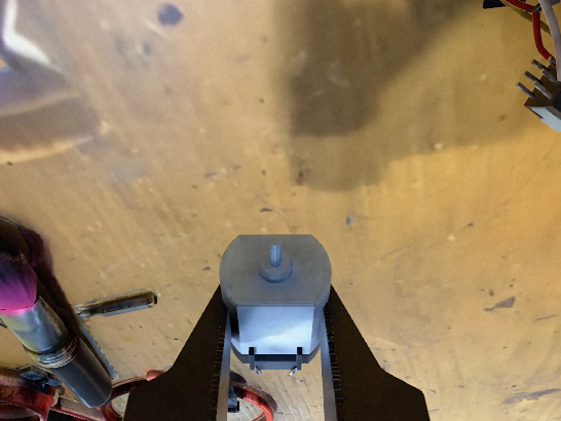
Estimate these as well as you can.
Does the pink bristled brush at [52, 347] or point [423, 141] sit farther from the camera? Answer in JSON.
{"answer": "pink bristled brush at [52, 347]"}
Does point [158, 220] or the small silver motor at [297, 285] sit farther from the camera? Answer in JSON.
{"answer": "point [158, 220]"}
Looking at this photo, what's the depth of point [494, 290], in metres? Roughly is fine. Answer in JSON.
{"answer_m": 0.20}
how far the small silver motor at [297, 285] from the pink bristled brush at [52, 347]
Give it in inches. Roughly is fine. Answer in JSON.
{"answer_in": 5}
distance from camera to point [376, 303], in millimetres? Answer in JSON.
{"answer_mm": 211}
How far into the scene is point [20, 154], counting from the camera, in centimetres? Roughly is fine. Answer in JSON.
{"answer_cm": 15}
